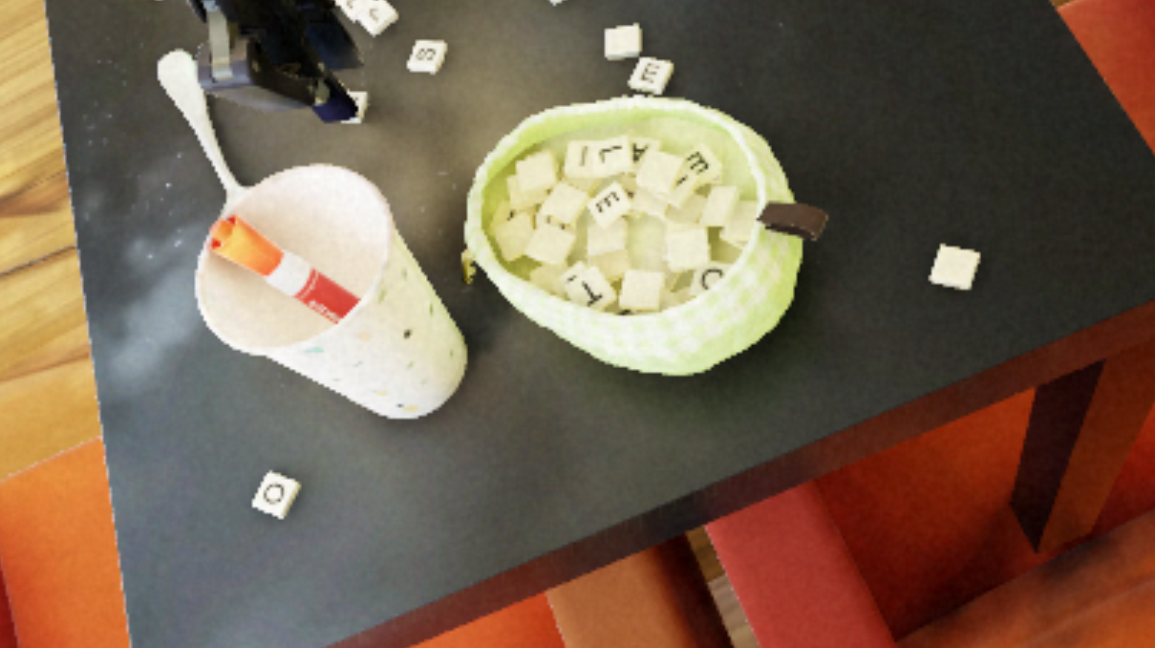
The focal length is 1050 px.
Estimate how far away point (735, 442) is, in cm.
49.0
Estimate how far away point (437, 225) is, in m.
0.57
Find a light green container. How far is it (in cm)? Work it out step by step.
Pixel: (723, 311)
Opposite edges: (573, 343), (706, 109)
Apparent size = √((706 - 573)² + (343 - 109)²) = 269 px
True size ≈ 12.2 cm
Depth = focal length × true size / apparent size = 1050 × 12.2 / 269 = 47.6 cm
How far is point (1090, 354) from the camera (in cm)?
50.7
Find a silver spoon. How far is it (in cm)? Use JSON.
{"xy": [181, 90], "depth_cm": 63.9}
